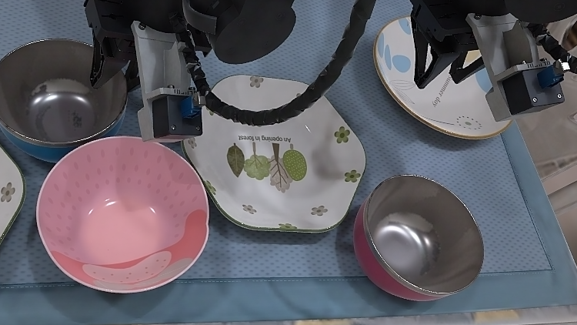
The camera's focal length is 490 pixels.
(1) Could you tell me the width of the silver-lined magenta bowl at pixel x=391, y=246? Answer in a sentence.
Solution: For the silver-lined magenta bowl at pixel x=391, y=246, the width is 4.6 in.
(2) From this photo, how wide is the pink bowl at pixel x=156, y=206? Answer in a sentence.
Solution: Width-wise, the pink bowl at pixel x=156, y=206 comes in at 5.4 in.
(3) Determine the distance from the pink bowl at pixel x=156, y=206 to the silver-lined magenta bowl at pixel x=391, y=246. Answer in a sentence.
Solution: As the crow flies, the pink bowl at pixel x=156, y=206 to the silver-lined magenta bowl at pixel x=391, y=246 is 9.5 in.
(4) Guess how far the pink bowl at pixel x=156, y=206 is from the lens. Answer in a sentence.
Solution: From the lens, the pink bowl at pixel x=156, y=206 is about 18.3 in away.
